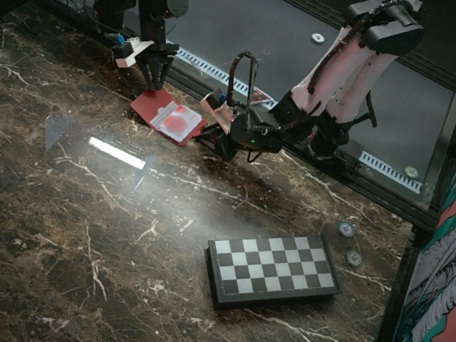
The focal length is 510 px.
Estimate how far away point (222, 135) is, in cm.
106.3
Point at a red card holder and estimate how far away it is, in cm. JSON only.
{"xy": [158, 103], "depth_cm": 117.7}
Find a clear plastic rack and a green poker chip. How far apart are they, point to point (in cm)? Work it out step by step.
Clear plastic rack: pixel (68, 128), depth ≈ 100.0 cm
Green poker chip: pixel (356, 260), depth ≈ 106.2 cm
Offset across the image ≈ 64.2 cm
Depth offset = 106.2 − 100.0 = 6.2 cm
Distance = √(offset across the image² + depth offset²) = √(64.2² + 6.2²) = 64.5 cm
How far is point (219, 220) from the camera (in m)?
1.04
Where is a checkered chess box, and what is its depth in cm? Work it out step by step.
Pixel: (273, 276)
Edge pixels: (208, 276), (334, 265)
Apparent size = √((334 − 208)² + (276 − 265)²) = 126 px
Actual size ≈ 25.0 cm
Distance = focal length × actual size / apparent size = 510 × 25.0 / 126 = 101.2 cm
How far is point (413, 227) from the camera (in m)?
1.18
